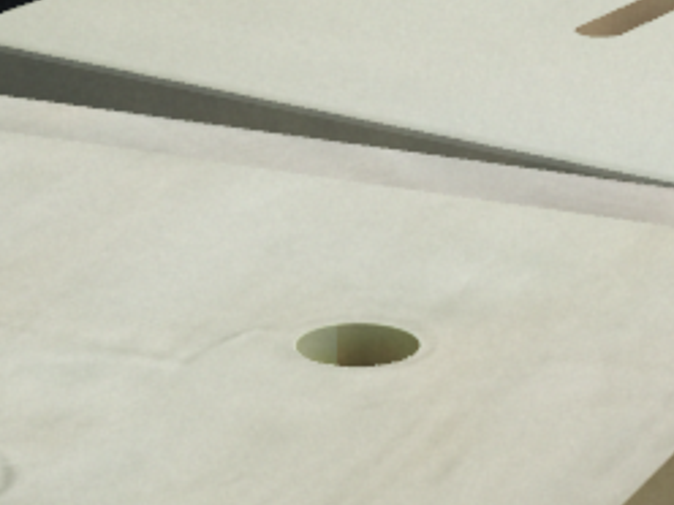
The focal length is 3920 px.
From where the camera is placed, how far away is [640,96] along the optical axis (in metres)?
0.510

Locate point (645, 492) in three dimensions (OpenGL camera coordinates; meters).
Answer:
(0.027, -0.021, -0.346)

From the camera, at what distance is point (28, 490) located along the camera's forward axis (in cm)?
34.4

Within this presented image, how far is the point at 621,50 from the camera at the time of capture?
530 millimetres

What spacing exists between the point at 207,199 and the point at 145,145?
2.1cm

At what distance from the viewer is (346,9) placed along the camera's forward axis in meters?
0.549

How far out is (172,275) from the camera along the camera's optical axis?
0.396 m

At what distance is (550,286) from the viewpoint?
393 mm

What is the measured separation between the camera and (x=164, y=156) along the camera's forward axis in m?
0.433

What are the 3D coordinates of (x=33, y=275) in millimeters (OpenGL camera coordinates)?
(-31, -2, -396)

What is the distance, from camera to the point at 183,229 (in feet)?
1.344

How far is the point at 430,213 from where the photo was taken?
1.359ft

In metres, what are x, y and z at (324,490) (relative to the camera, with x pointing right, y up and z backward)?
(-0.001, -0.021, -0.344)
